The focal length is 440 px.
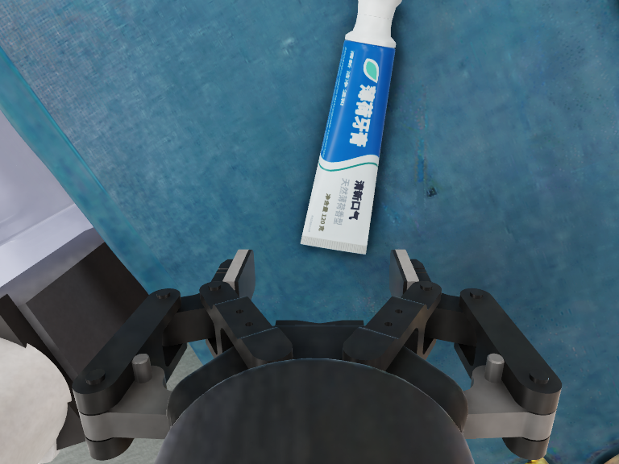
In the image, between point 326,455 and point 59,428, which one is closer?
point 326,455

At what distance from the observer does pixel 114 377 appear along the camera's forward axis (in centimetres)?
12.6

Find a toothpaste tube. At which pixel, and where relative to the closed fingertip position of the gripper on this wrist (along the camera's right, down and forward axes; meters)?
(346, 209), offset (0.024, -0.036, 0.143)

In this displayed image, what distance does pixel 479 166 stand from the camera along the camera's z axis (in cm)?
35.9

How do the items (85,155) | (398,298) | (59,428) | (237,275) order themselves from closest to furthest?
(398,298) → (237,275) → (85,155) → (59,428)

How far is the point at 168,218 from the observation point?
39.0 centimetres

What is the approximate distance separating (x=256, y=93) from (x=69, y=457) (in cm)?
167.7

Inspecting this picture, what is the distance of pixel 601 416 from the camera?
446 millimetres

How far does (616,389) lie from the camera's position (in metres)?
0.432

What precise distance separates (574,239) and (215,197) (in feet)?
1.043

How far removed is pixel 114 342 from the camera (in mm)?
142

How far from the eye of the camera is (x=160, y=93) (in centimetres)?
35.2

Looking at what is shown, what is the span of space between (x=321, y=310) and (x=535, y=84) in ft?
0.868

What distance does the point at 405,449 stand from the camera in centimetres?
7.3

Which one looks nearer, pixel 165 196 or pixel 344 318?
pixel 165 196

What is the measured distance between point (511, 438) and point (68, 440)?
1.588 feet

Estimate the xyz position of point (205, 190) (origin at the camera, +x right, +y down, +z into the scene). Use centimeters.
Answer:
(-8.9, -3.6, 37.9)

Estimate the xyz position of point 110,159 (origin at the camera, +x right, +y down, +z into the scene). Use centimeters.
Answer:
(-16.6, -6.0, 37.3)
